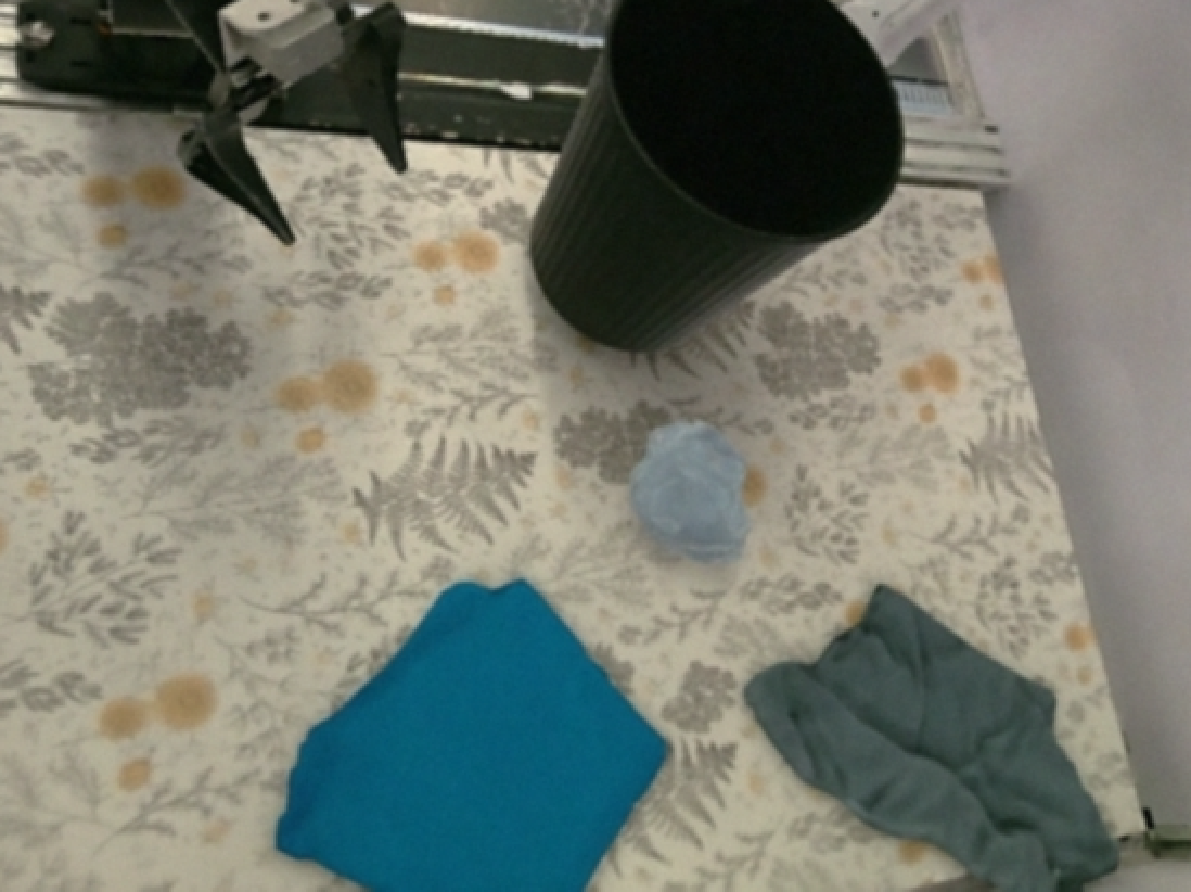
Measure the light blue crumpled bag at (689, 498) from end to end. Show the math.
Physical size: about 11.8 cm
Edges: (685, 423), (693, 559)
Size in the image = sqrt((693 - 685)^2 + (559 - 423)^2) = 136 px
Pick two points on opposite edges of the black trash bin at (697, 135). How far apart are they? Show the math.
Physical size: about 22.0 cm
Edges: (577, 116), (865, 225)
Size in the image = sqrt((865 - 577)^2 + (225 - 116)^2) = 308 px
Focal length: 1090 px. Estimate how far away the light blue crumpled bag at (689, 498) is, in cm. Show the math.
Depth = focal length * physical size / size in the image = 1090 * 11.8 / 136 = 94.6 cm
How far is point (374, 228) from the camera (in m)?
0.944
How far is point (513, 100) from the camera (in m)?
1.050
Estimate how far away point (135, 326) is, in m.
0.836
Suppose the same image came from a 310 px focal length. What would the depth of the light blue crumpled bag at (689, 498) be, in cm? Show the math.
Depth = focal length * physical size / size in the image = 310 * 11.8 / 136 = 26.9 cm
